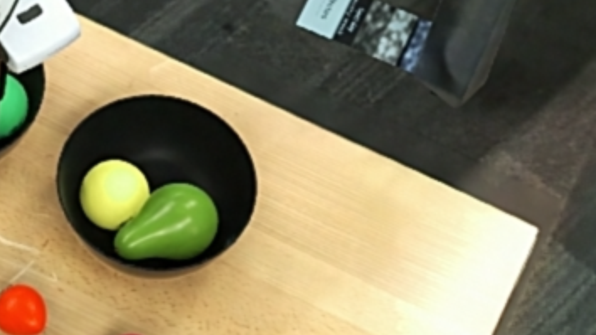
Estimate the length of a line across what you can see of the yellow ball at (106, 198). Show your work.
Physical span ≈ 5.9 cm
Opposite edges: (88, 216), (137, 168)
Apparent span = √((137 - 88)² + (216 - 168)²) = 69 px
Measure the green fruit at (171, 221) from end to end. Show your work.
Physical span ≈ 7.6 cm
Opposite edges: (130, 221), (218, 221)
Apparent span = 218 - 130 = 88 px
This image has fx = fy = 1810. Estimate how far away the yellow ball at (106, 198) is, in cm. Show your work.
Distance = focal length · physical span / apparent span = 1810 · 5.9 / 69 = 154.8 cm
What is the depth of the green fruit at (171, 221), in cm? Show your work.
Distance = focal length · physical span / apparent span = 1810 · 7.6 / 88 = 156.3 cm
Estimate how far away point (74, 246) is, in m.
1.573
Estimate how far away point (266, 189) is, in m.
1.614
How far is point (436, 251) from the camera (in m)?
1.589
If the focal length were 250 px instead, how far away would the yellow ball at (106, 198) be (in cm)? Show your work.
Distance = focal length · physical span / apparent span = 250 · 5.9 / 69 = 21.4 cm
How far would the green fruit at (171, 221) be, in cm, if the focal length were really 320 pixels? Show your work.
Distance = focal length · physical span / apparent span = 320 · 7.6 / 88 = 27.6 cm
